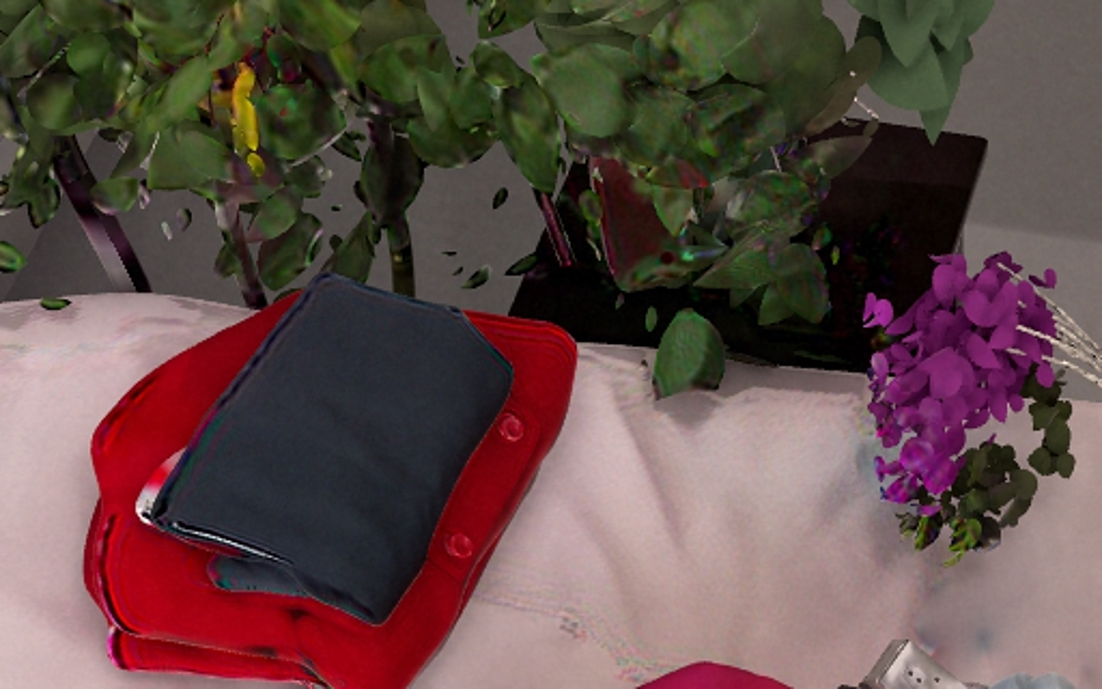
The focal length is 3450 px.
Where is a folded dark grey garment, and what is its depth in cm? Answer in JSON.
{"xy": [311, 436], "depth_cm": 274.1}
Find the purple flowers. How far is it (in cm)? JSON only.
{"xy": [1016, 315], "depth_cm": 276.8}
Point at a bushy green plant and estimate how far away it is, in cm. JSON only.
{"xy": [676, 85], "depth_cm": 278.2}
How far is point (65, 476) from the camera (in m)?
2.92
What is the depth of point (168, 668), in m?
2.76
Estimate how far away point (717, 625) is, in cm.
278.3
